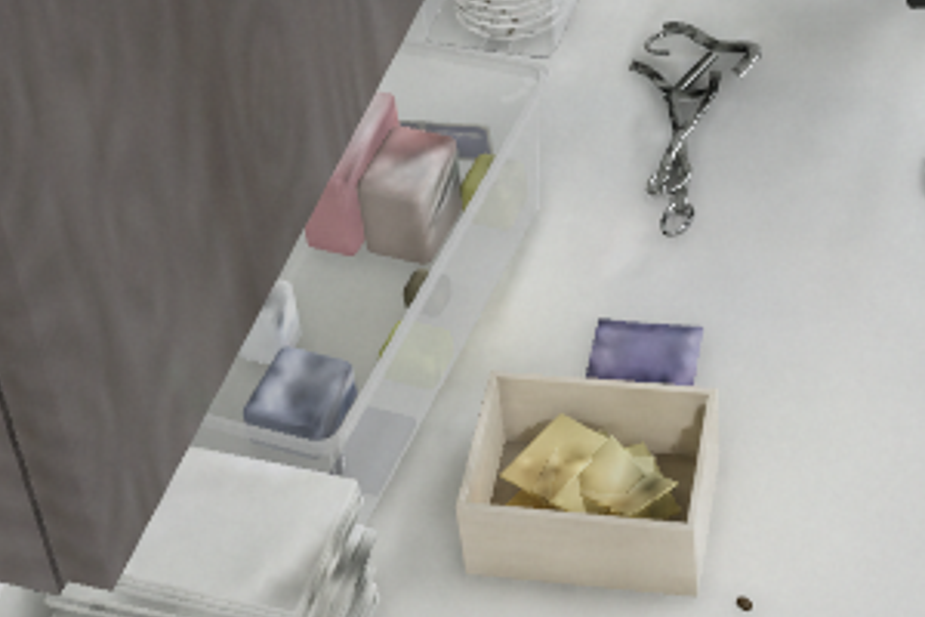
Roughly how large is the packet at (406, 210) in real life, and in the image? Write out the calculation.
Actual size ≈ 9.0 cm
Edge pixels: (397, 259), (423, 129)
Size in pixels = sqrt((423 - 397)^2 + (259 - 129)^2) = 133 px
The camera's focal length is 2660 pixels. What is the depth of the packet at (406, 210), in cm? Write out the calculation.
Distance from the camera = focal length * actual size / size in pixels = 2660 * 9.0 / 133 = 180.0 cm
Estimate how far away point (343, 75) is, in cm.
99.2
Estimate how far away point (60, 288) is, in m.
0.792
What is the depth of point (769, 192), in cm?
183.3
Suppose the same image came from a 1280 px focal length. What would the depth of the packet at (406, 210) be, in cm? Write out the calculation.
Distance from the camera = focal length * actual size / size in pixels = 1280 * 9.0 / 133 = 86.6 cm
